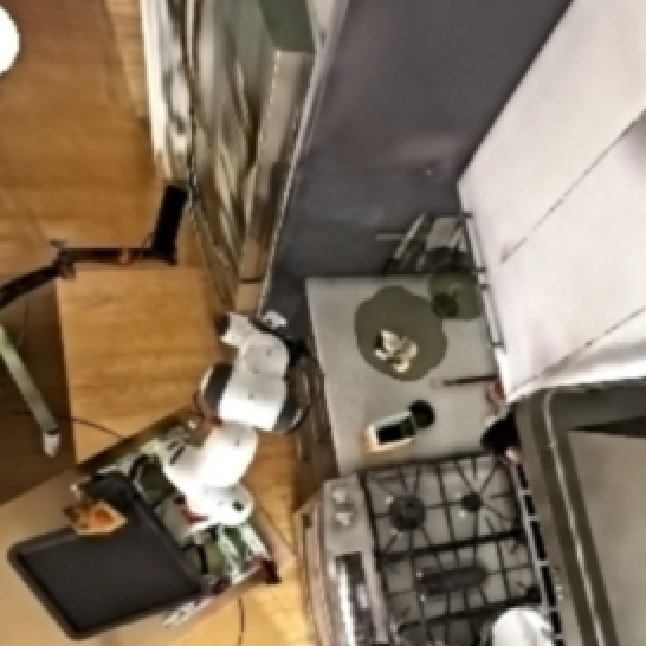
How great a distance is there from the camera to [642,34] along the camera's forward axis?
1.085 meters

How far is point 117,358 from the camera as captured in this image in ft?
9.089

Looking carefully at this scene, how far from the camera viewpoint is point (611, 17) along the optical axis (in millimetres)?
1159

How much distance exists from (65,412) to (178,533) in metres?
1.152

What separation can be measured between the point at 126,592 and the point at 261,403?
73.7cm

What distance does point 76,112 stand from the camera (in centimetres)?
324.6

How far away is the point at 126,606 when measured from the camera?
1548mm

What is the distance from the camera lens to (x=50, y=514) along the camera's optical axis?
176.2cm

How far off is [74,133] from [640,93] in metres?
2.719

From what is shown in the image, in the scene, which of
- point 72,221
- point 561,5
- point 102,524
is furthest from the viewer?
point 72,221

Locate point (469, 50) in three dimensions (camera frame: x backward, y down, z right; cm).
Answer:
(-134.4, -51.1, 30.3)

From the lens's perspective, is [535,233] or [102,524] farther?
[102,524]

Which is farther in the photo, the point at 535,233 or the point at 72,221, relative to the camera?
the point at 72,221

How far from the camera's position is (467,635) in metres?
1.705

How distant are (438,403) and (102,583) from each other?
1.163m

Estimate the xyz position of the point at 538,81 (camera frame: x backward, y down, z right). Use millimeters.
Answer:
(-1370, -472, 457)

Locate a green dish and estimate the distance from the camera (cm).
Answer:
(370, 325), 194.0 cm

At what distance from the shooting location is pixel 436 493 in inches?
74.39
